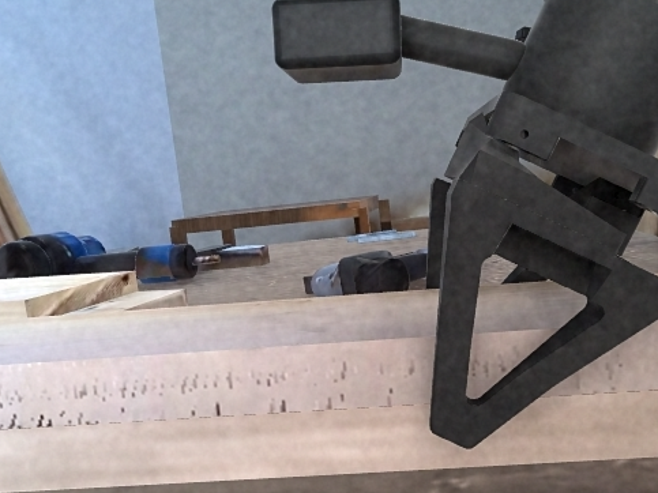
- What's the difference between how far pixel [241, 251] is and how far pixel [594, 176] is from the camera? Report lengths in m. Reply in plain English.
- Relative to the camera, pixel [241, 251] is deeper than pixel [594, 176] by 0.893 m.
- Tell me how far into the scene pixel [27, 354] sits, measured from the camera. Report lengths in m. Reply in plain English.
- Pixel [27, 354] lies at roughly 0.219 m from the camera.
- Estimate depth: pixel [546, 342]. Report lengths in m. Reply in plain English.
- The scene depth at pixel [546, 342] is 0.184 m.
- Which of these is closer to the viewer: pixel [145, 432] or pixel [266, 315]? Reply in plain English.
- In the comparison between pixel [145, 432] and pixel [266, 315], the closer to the camera is pixel [145, 432].
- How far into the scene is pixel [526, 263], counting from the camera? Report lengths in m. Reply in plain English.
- Pixel [526, 263] lies at roughly 0.172 m from the camera.
